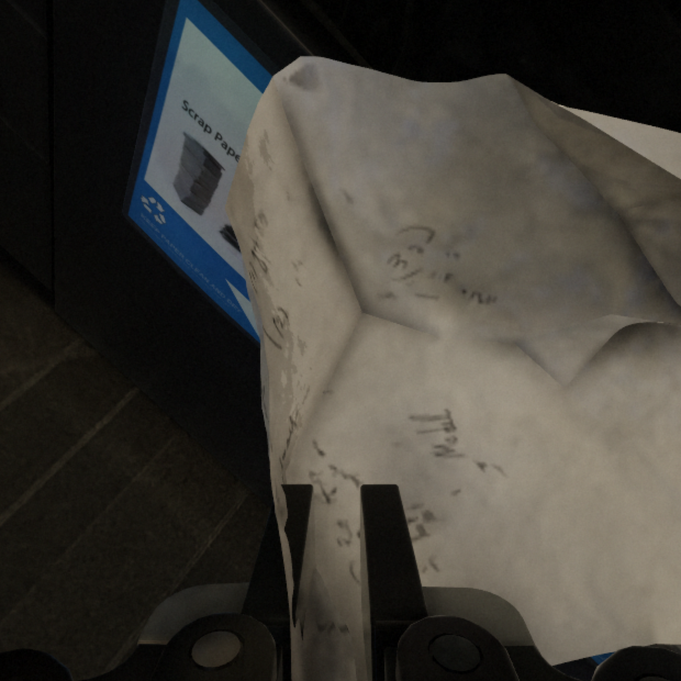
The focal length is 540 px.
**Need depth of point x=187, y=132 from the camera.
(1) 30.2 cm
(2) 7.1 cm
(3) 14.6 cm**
1

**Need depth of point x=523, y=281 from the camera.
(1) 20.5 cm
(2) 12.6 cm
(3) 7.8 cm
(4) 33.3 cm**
2

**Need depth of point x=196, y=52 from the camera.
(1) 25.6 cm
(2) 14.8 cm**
1

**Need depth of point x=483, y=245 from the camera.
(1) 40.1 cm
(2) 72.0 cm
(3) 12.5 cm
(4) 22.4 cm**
3

